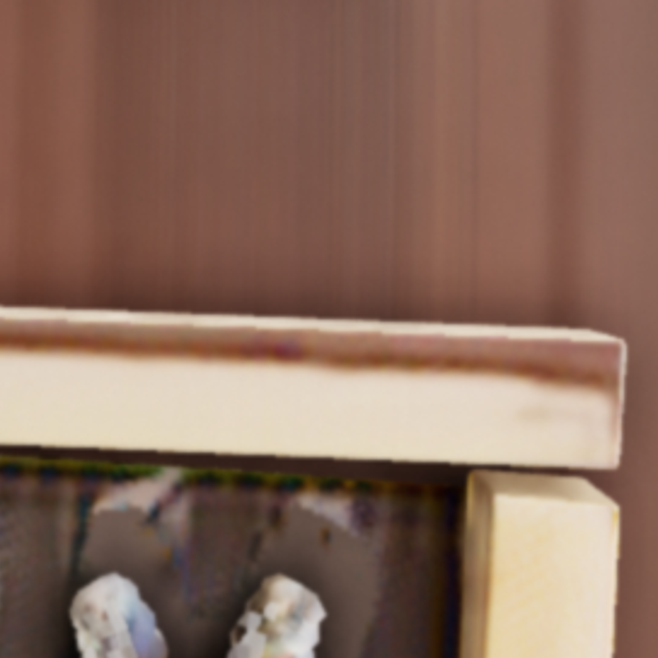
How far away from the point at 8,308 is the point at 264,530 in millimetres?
54

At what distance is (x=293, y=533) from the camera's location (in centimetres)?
24.9

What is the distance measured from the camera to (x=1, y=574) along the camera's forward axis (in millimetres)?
247

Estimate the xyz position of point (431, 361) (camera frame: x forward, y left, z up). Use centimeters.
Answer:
(22.7, -1.5, -0.5)

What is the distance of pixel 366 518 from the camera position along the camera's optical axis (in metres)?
0.249

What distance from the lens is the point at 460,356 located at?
0.227 m

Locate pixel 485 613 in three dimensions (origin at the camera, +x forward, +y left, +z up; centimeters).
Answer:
(22.9, -2.2, -4.1)

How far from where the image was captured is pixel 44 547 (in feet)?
0.810

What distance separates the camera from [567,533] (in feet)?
0.749

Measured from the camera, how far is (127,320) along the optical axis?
0.225 metres

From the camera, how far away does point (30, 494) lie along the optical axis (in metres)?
0.246

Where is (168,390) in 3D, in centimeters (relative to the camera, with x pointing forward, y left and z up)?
(22.5, 2.4, -0.9)

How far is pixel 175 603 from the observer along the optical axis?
0.816ft
